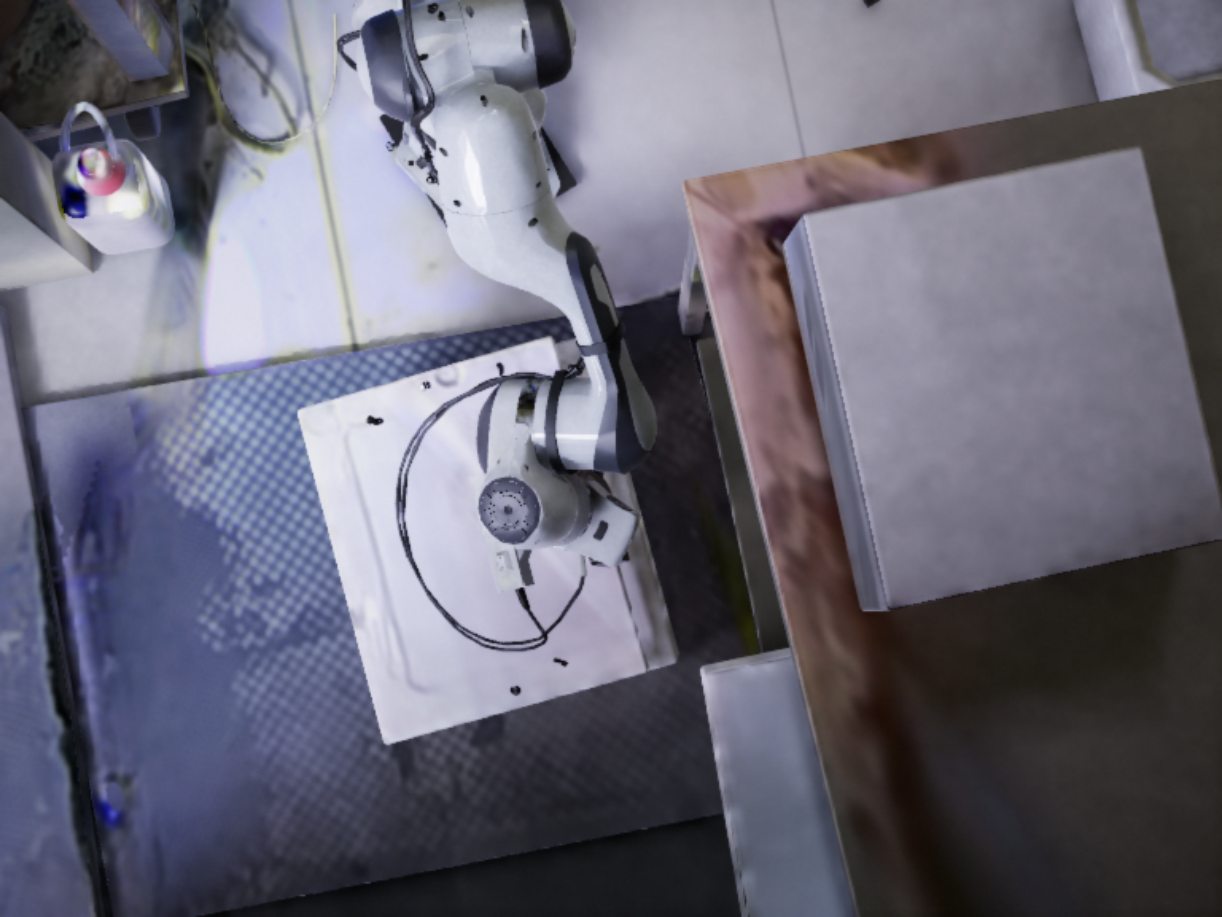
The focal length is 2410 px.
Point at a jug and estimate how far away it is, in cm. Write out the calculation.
Pixel: (116, 222)
Endpoints: (70, 225), (141, 153)
Size in the image = √((141 − 70)² + (225 − 153)²) = 101 px
Actual size ≈ 11.8 cm
Distance from the camera = focal length × actual size ÷ size in the image = 2410 × 11.8 ÷ 101 = 281.6 cm
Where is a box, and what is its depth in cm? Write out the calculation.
Pixel: (1042, 362)
Endpoints: (961, 181), (1046, 577)
Size in the image = √((1046 − 961)² + (577 − 181)²) = 405 px
Actual size ≈ 35.0 cm
Distance from the camera = focal length × actual size ÷ size in the image = 2410 × 35.0 ÷ 405 = 208.3 cm
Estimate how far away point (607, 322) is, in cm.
242.3
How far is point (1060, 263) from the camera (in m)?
2.095
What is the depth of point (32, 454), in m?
3.020
